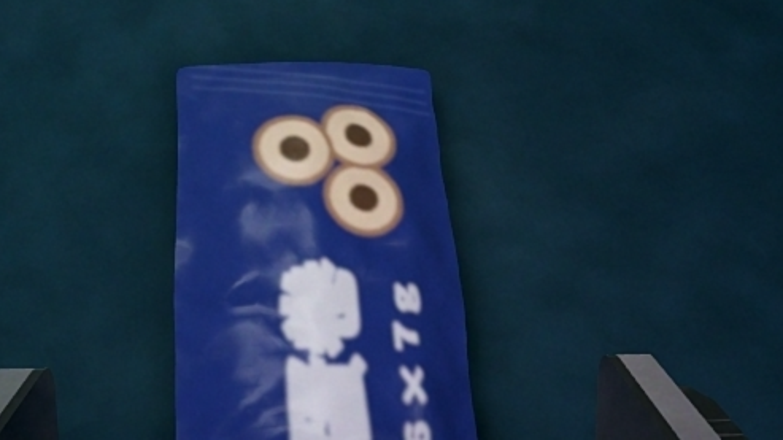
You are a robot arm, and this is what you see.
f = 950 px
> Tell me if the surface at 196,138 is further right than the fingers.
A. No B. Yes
A
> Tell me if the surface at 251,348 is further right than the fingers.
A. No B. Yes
A
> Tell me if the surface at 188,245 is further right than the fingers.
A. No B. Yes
A
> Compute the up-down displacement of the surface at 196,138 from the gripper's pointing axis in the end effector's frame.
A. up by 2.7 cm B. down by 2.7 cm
A
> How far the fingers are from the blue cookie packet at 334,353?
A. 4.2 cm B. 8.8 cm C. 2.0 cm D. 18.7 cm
A
